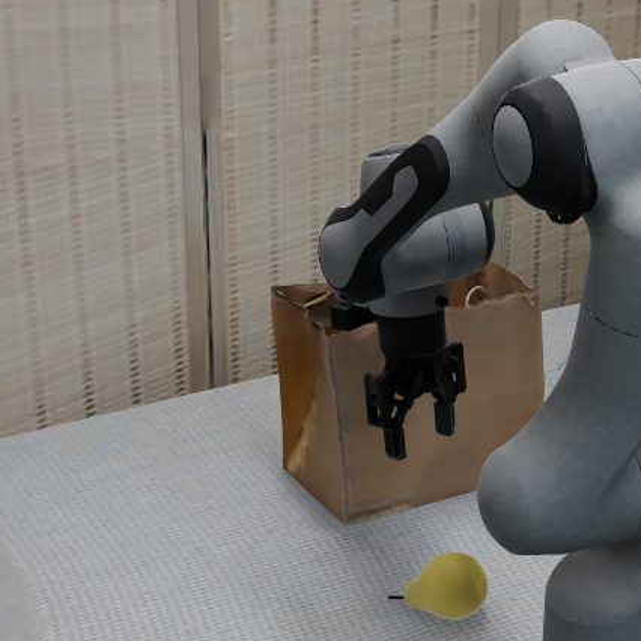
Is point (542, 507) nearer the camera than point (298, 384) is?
Yes

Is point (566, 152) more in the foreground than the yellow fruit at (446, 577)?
Yes

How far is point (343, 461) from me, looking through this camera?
2.24 metres

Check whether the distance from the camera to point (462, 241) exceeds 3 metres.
No

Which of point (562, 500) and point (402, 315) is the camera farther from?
Point (402, 315)

